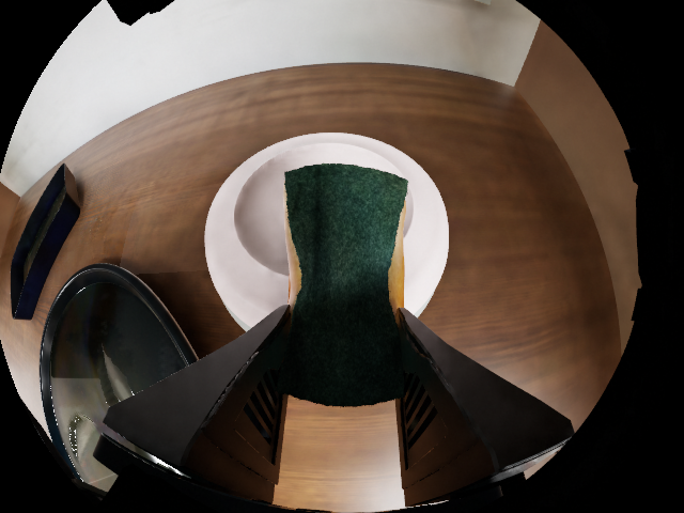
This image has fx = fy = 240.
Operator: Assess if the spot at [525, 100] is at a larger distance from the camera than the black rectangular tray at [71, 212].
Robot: Yes
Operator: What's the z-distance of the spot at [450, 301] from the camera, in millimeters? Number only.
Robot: 169
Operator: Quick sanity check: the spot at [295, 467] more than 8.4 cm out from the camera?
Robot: Yes
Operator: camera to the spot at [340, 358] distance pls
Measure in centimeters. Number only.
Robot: 7.8
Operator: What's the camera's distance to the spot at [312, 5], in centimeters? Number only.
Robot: 19.7
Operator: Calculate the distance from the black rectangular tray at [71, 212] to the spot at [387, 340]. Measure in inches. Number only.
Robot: 17.7
